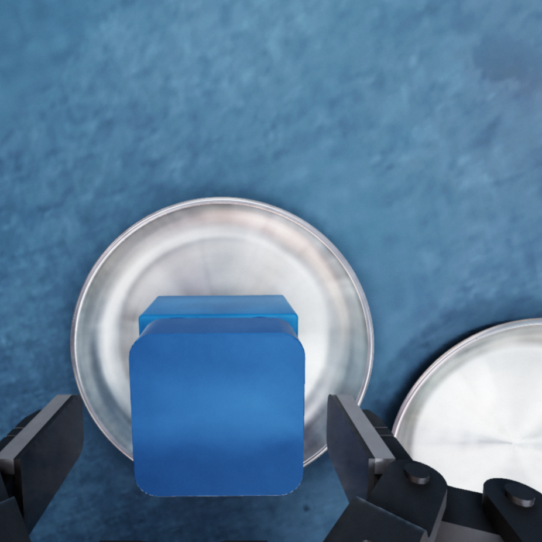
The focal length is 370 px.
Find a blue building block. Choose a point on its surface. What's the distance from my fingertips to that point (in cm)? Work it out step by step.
Where the fingertips would meet: at (206, 410), depth ~ 13.3 cm
Blue building block: at (214, 370), depth ~ 12.4 cm
Ahead = object depth - fingertip depth = 12.4 - 13.3 = -0.9 cm
Right of the fingertips ~ 0.3 cm
Down from the fingertips ~ -1.7 cm
Total distance = sqrt(ahead**2 + right**2 + down**2) = sqrt((-0.9)**2 + 0.3**2 + (-1.7)**2) = 1.9 cm
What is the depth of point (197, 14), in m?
0.165
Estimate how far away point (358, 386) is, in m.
0.171
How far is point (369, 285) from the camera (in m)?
0.180
